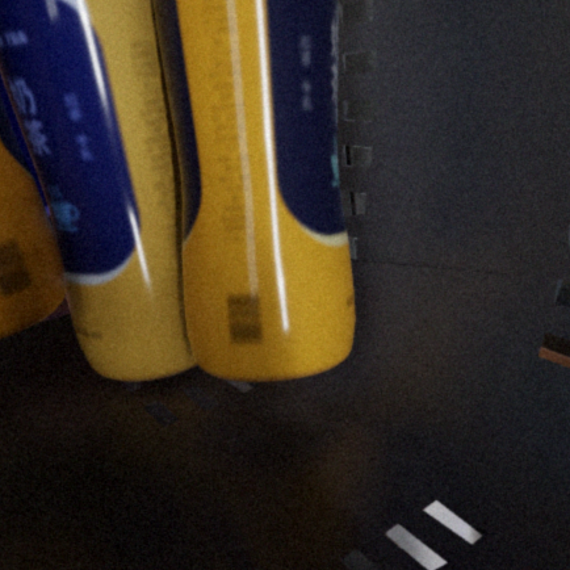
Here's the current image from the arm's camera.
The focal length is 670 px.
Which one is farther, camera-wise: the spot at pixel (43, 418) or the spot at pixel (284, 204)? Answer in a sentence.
Ranking the spot at pixel (43, 418) and the spot at pixel (284, 204) by depth, the farther comes out as the spot at pixel (43, 418).
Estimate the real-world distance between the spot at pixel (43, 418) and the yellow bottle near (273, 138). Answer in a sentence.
The direct distance between the spot at pixel (43, 418) and the yellow bottle near (273, 138) works out to 14.9 centimetres.
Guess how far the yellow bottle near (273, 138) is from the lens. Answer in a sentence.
The range from the camera to the yellow bottle near (273, 138) is 23.3 centimetres.
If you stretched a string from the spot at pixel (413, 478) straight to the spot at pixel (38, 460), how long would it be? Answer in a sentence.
A straight line from the spot at pixel (413, 478) to the spot at pixel (38, 460) would be 13.8 centimetres long.
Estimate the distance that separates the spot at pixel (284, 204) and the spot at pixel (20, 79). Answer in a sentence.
The Euclidean distance from the spot at pixel (284, 204) to the spot at pixel (20, 79) measures 10.7 centimetres.
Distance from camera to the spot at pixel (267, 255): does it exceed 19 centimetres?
Yes.
